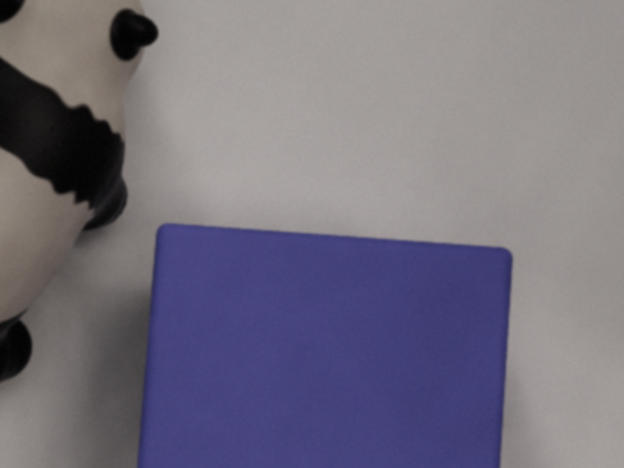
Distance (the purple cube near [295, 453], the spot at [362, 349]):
2 centimetres.
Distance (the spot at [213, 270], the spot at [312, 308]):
2 centimetres.
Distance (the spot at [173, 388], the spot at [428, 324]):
4 centimetres.
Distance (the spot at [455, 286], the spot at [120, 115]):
7 centimetres.
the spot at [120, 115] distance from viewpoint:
62 centimetres.
